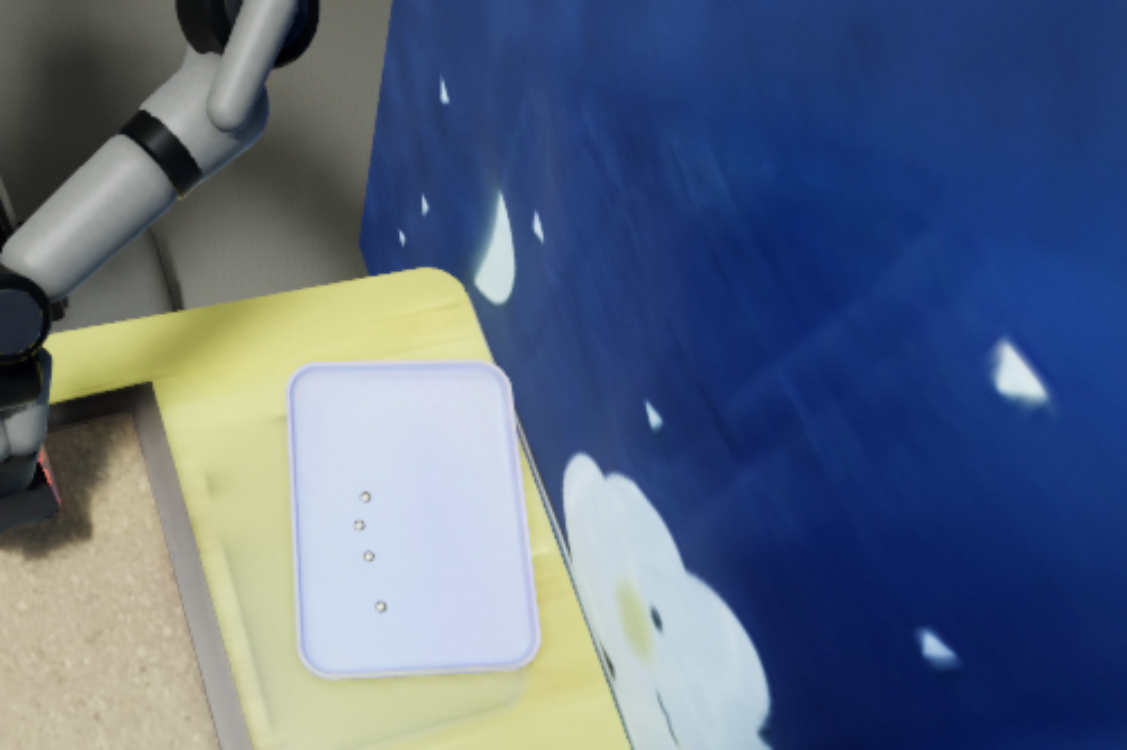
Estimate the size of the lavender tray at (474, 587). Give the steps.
Actual size ≈ 30.8 cm
Edge pixels: (404, 361), (420, 675)
Size in pixels = √((420 − 404)² + (675 − 361)²) = 314 px
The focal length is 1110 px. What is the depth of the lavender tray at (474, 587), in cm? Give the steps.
Depth = focal length × actual size / size in pixels = 1110 × 30.8 / 314 = 108.9 cm
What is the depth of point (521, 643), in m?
1.01
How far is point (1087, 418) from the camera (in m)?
0.44
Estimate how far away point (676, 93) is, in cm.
63.9
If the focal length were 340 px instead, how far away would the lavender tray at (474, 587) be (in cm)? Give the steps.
Depth = focal length × actual size / size in pixels = 340 × 30.8 / 314 = 33.4 cm
